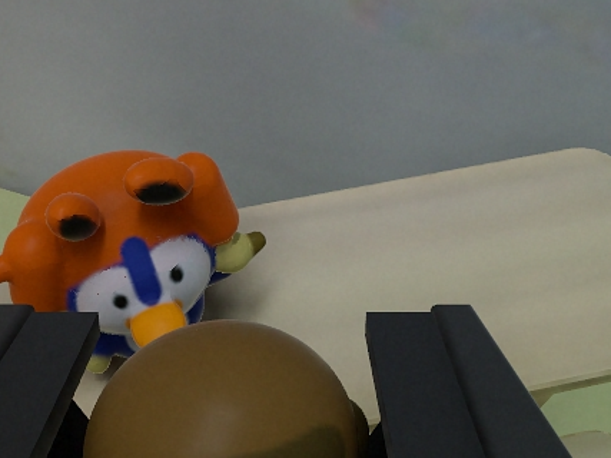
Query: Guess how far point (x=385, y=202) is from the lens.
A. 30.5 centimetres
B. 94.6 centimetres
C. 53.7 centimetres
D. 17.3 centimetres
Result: D
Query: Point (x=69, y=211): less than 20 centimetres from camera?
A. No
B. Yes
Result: B
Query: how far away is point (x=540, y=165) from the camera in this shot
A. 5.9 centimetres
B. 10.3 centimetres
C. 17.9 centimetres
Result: C
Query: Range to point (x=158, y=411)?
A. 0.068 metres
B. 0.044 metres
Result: A
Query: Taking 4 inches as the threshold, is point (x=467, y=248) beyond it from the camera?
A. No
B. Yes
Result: B
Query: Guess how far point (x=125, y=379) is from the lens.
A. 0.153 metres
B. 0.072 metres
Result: B
